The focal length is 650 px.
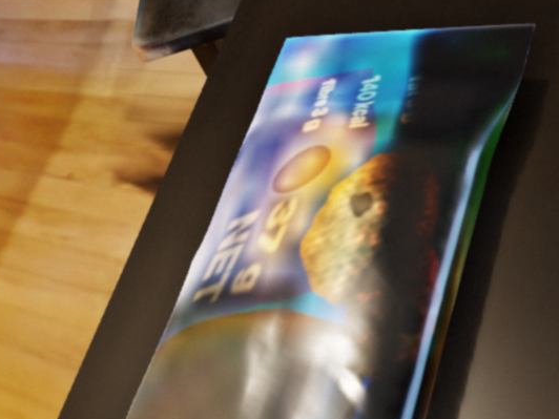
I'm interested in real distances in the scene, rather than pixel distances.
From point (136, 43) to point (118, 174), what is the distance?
558mm

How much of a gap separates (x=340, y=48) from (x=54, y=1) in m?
1.505

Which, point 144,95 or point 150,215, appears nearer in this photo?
point 150,215

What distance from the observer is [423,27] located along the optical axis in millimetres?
140

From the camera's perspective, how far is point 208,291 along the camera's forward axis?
0.341ft

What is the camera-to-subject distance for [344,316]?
9.4 centimetres

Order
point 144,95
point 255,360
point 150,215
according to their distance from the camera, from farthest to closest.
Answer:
point 144,95, point 150,215, point 255,360

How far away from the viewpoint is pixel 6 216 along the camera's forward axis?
1.179 m

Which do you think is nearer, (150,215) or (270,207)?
(270,207)

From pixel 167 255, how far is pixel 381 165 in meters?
0.049

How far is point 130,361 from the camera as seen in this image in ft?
0.397

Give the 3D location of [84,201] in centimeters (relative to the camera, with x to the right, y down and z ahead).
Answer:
(-35.6, -1.6, 114.4)

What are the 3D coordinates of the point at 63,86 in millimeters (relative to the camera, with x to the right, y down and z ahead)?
(-452, -258, 1309)

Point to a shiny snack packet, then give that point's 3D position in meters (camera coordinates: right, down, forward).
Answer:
[328,255], at (0.007, 0.007, 0.099)

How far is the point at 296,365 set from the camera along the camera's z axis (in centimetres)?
9.2

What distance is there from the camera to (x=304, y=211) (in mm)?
104

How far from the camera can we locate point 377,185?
103mm

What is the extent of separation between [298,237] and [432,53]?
0.145 ft
